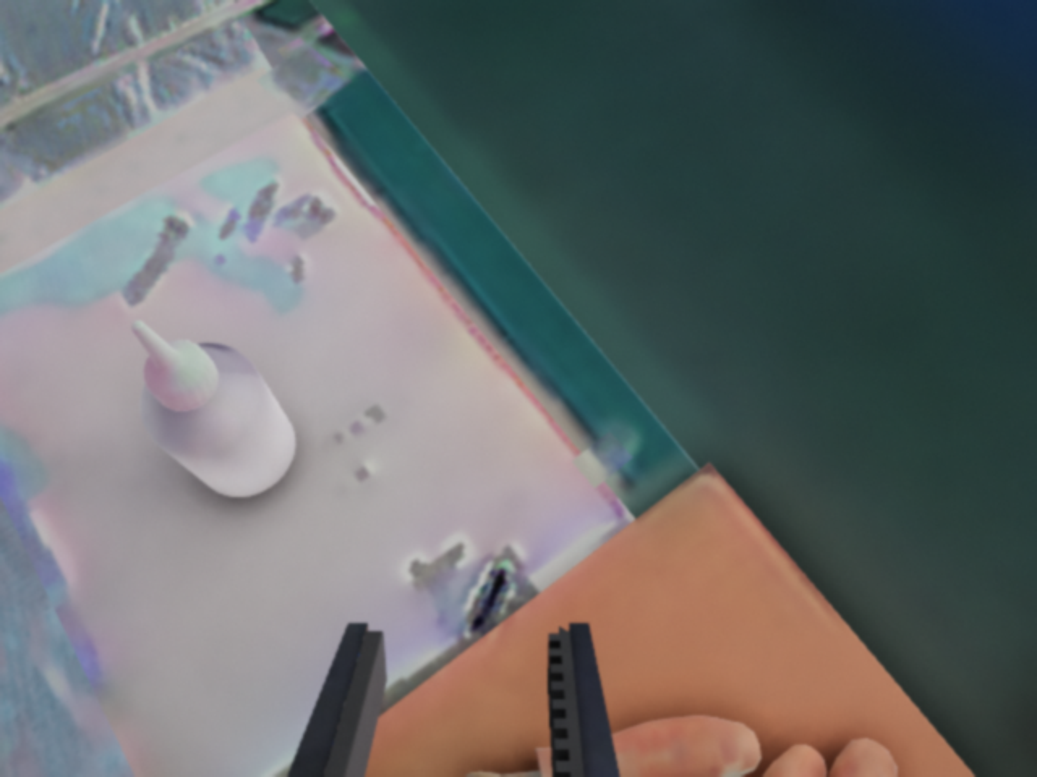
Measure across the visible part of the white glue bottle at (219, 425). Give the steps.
Real size ≈ 3.1 cm
Edges: (175, 459), (268, 389)
Apparent size = sqrt((268 - 175)^2 + (459 - 389)^2) = 116 px
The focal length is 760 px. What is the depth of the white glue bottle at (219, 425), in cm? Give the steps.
Depth = focal length * real size / apparent size = 760 * 3.1 / 116 = 20.3 cm
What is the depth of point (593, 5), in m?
0.355
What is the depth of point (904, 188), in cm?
31.4
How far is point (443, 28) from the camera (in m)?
0.351
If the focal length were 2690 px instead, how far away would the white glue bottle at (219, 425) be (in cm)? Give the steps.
Depth = focal length * real size / apparent size = 2690 * 3.1 / 116 = 71.9 cm
